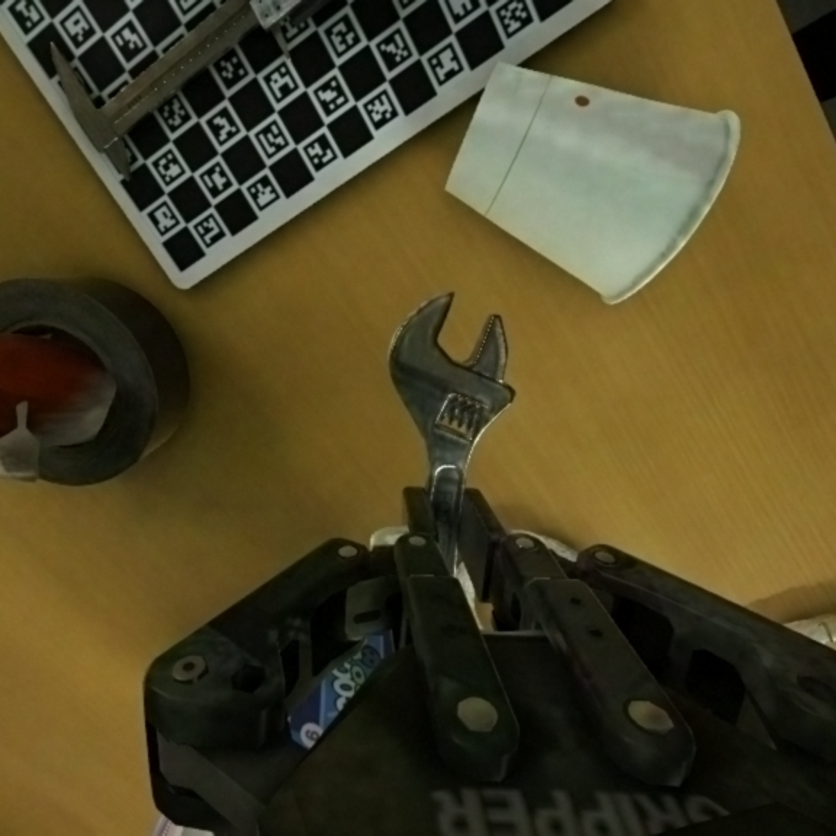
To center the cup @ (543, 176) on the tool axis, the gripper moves 0.055 m right and 0.126 m up.
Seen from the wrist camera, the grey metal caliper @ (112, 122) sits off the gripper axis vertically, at 0.167 m up.
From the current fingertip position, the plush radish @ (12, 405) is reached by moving 0.199 m left, 0.021 m up and 0.075 m forward.
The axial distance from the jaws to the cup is 0.080 m.
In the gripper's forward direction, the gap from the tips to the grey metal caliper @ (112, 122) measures 0.147 m.
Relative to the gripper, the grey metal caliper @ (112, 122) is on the left.
